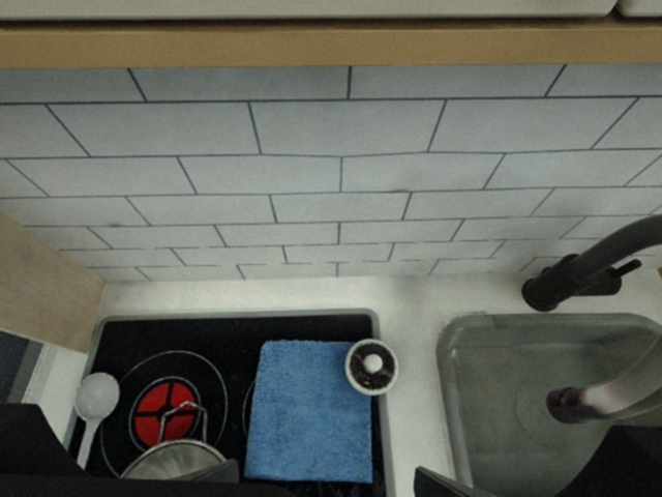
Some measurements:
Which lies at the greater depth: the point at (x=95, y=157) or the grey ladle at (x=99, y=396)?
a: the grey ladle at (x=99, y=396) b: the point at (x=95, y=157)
a
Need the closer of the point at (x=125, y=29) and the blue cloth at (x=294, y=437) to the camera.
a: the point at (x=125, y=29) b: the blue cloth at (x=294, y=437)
a
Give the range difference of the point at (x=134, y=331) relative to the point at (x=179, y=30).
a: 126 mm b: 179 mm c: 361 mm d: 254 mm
d
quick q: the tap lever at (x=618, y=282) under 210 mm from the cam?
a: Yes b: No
b
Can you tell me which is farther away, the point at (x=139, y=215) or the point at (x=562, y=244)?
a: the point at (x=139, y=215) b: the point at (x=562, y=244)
b
